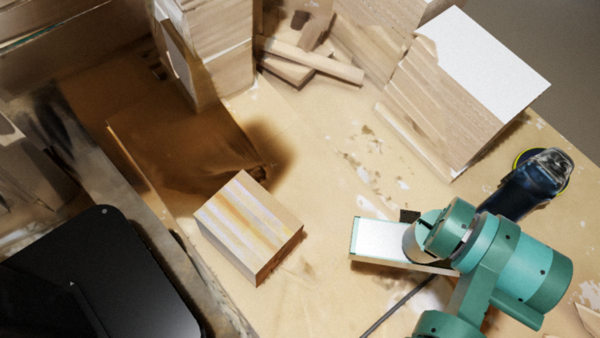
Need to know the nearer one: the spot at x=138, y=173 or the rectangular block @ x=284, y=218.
The rectangular block @ x=284, y=218

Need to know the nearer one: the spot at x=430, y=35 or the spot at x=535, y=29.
The spot at x=430, y=35

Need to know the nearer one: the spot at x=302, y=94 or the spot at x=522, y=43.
The spot at x=302, y=94

